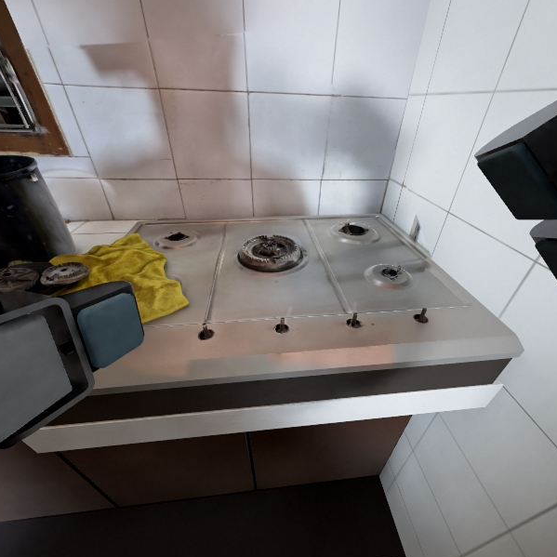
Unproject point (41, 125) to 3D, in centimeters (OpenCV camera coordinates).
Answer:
(-56.3, -36.5, 63.7)

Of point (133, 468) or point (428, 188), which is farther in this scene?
point (133, 468)

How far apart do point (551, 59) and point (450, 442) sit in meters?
0.687

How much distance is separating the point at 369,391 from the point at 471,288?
0.932 ft

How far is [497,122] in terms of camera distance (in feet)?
1.351

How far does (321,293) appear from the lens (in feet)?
1.567

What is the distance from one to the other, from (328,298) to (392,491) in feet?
2.692

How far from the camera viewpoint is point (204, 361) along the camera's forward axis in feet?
1.142

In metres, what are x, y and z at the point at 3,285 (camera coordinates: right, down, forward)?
(-0.458, 0.011, 0.447)

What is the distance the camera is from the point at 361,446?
0.749 m

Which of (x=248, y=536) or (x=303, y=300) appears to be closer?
(x=303, y=300)

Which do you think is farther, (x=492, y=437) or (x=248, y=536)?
(x=248, y=536)

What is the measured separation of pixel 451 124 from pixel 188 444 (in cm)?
93.3

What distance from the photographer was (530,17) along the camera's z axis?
35.5cm

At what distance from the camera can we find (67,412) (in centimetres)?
36.5

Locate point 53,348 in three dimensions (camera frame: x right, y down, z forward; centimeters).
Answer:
(-6.5, 2.0, 7.7)

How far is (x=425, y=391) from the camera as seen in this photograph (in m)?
0.412

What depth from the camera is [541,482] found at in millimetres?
366

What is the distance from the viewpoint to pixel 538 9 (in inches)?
13.53

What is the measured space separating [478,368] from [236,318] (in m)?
0.388

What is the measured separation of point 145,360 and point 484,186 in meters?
0.608

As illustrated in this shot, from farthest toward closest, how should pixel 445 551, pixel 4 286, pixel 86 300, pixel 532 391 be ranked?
pixel 445 551
pixel 4 286
pixel 532 391
pixel 86 300

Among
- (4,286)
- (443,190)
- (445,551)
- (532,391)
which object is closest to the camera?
(532,391)
